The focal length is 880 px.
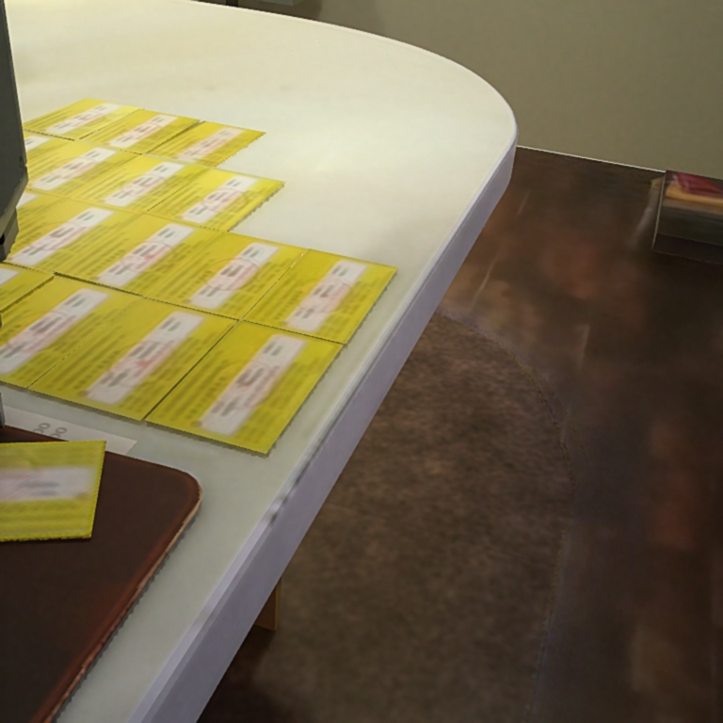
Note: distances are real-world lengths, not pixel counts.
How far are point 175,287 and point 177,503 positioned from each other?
17.0 centimetres

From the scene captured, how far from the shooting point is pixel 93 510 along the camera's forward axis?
0.313 meters

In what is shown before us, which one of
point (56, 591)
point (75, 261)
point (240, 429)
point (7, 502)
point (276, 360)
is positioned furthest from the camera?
point (75, 261)

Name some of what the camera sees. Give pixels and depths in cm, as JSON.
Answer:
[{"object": "yellow coupon", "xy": [129, 250], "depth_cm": 49.3}, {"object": "flat yellow rectangle", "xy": [101, 114], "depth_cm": 69.3}]

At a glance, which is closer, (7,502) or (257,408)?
(7,502)

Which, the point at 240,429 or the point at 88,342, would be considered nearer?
the point at 240,429

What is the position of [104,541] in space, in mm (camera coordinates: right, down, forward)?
(-88, 62, 303)

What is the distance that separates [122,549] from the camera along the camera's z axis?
0.986 feet

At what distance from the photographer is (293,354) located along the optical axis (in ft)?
1.362

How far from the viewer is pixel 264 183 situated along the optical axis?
0.594 metres

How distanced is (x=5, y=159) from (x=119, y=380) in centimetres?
11.8

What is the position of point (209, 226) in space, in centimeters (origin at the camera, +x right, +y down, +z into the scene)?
(-9.1, -8.1, 52.9)

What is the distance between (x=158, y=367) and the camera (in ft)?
1.305

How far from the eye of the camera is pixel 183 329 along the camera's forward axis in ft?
1.400

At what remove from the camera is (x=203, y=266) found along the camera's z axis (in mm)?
484

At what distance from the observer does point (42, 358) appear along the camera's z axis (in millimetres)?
397

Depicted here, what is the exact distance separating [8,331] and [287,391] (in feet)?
0.452

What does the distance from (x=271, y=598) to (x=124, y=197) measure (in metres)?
0.891
